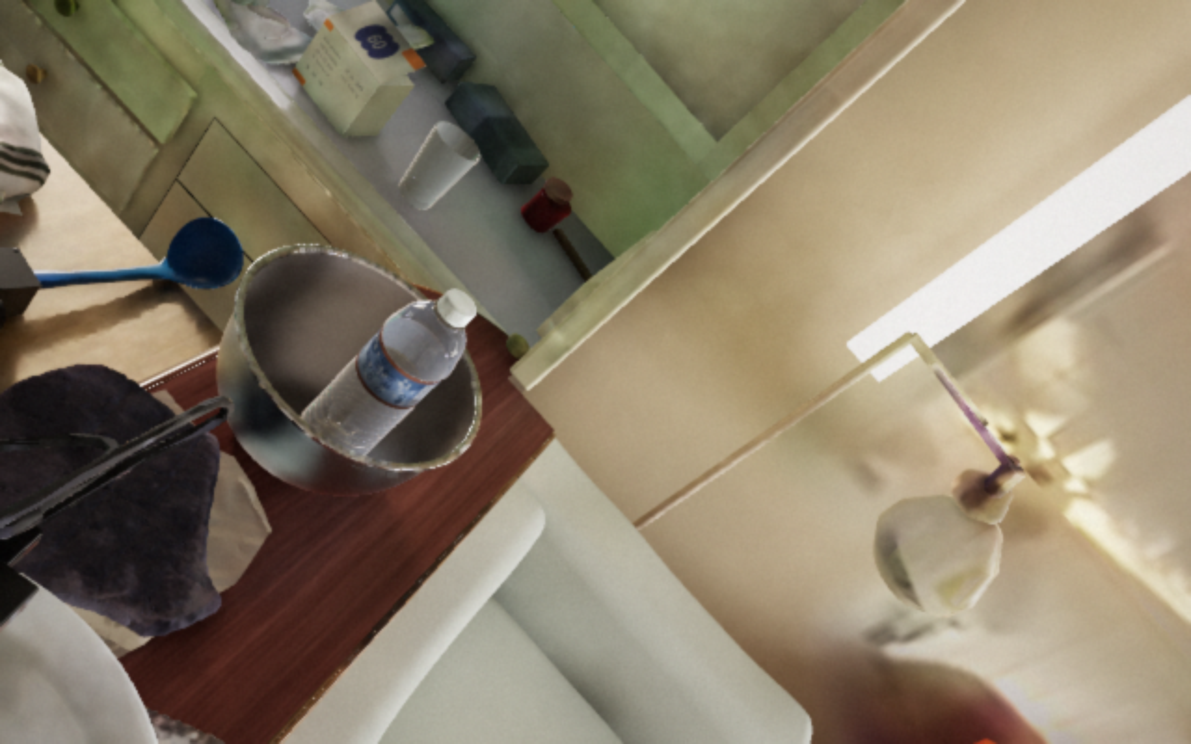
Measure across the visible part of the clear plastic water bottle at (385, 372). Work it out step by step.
Physical span: about 5.9 cm
Endpoints: (363, 349), (416, 403)
Apparent span = sqrt((416 - 363)^2 + (403 - 349)^2) = 76 px
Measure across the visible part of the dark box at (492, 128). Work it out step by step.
Physical span: about 22.3 cm
Endpoints: (460, 82), (532, 183)
Apparent span = sqrt((532 - 460)^2 + (183 - 82)^2) = 124 px
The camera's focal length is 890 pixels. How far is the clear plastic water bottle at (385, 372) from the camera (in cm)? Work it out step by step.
Distance from the camera = focal length * physical span / apparent span = 890 * 5.9 / 76 = 69.1 cm
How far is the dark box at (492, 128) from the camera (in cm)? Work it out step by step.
Distance from the camera = focal length * physical span / apparent span = 890 * 22.3 / 124 = 160.1 cm
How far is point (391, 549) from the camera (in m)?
0.76
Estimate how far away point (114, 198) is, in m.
1.51
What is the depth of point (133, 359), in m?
0.88
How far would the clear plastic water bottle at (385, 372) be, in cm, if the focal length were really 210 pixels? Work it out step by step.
Distance from the camera = focal length * physical span / apparent span = 210 * 5.9 / 76 = 16.3 cm
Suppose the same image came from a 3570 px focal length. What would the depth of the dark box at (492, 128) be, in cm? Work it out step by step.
Distance from the camera = focal length * physical span / apparent span = 3570 * 22.3 / 124 = 642.0 cm
